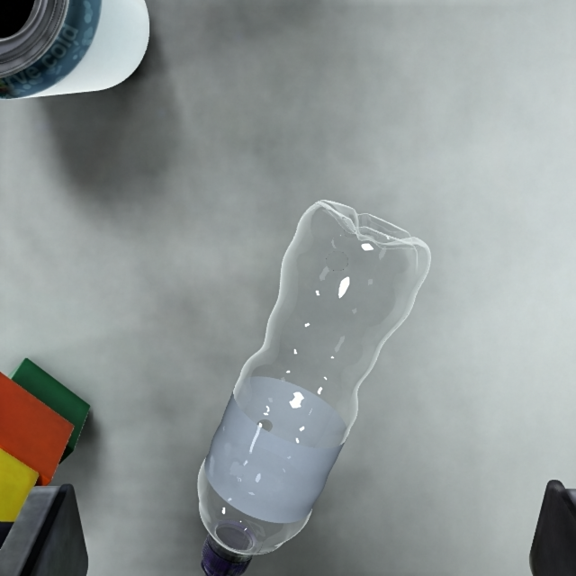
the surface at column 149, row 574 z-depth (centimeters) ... 43
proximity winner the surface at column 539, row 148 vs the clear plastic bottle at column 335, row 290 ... clear plastic bottle at column 335, row 290
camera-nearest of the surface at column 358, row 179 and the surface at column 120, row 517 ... surface at column 358, row 179
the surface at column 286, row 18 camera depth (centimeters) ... 32
